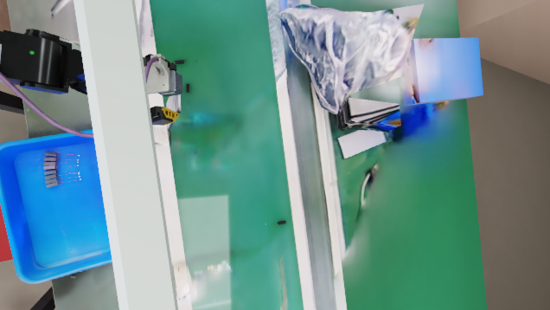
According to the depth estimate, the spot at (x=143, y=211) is 29.0 cm from the camera.
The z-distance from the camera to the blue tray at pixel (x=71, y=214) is 82.4 cm.
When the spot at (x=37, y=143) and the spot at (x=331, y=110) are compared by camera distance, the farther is the spot at (x=331, y=110).
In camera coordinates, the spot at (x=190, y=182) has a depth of 92.4 cm.
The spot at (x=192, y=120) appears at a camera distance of 92.1 cm.
